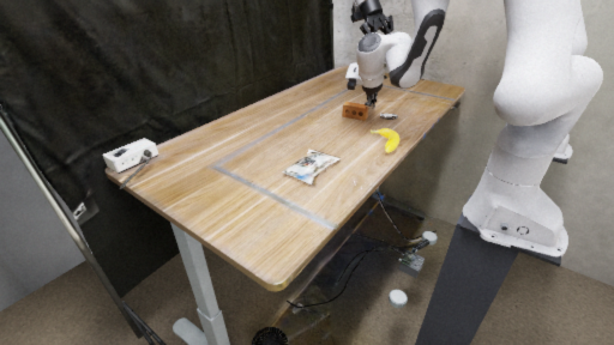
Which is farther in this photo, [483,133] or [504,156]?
[483,133]

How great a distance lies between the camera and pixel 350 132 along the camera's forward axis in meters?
1.205

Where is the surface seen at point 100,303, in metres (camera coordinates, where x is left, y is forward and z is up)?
(1.028, 1.578, -0.652)

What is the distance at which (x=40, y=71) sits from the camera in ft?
2.591

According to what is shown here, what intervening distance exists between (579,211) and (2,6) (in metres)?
2.282

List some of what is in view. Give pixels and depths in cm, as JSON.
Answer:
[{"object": "yellow banana", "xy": [392, 144], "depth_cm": 106.1}, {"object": "orange-brown brick", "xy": [362, 110], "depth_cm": 126.8}, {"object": "white box", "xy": [119, 158], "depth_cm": 96.2}]

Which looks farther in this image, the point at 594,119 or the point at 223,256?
the point at 594,119

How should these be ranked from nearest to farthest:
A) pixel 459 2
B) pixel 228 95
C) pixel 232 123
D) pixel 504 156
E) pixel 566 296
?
1. pixel 504 156
2. pixel 232 123
3. pixel 228 95
4. pixel 459 2
5. pixel 566 296

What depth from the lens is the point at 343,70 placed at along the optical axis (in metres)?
1.890

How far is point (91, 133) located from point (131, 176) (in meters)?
0.180

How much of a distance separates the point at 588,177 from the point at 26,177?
2.612 metres

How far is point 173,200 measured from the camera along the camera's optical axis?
86.6cm

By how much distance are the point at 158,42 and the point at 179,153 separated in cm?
36.5

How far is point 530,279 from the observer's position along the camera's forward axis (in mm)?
1685

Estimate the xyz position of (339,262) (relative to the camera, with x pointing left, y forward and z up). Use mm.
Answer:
(-185, 1784, -509)

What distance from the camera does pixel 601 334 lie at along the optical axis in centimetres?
143.6

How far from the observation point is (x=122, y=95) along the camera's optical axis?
0.993 meters

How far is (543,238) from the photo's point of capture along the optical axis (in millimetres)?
701
